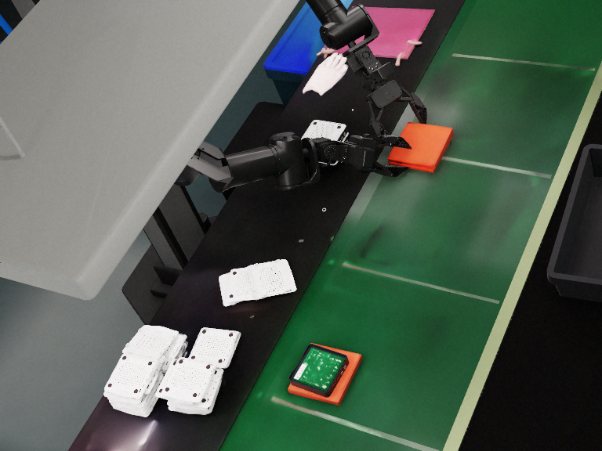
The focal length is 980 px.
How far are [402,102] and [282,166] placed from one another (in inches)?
21.43

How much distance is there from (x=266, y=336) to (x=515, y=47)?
110.3 cm

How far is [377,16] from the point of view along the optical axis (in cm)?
295.3

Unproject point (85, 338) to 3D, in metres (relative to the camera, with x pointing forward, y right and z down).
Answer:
(3.417, -0.752, 0.396)

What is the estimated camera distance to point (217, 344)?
89.06 inches

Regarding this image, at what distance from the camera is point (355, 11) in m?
2.52

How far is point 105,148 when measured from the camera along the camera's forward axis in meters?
1.13

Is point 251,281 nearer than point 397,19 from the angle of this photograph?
Yes

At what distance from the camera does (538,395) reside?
78.20 inches

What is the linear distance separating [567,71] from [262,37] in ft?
5.17

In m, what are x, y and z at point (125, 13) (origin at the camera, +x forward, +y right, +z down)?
(1.307, -0.235, -0.284)

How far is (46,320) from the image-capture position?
352.4 cm

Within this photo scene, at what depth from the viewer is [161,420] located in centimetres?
218.9

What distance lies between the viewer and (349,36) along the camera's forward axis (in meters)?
2.52

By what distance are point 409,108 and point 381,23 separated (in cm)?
39.7

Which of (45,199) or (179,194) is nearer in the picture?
(45,199)

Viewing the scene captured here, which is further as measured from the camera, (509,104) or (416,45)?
(416,45)
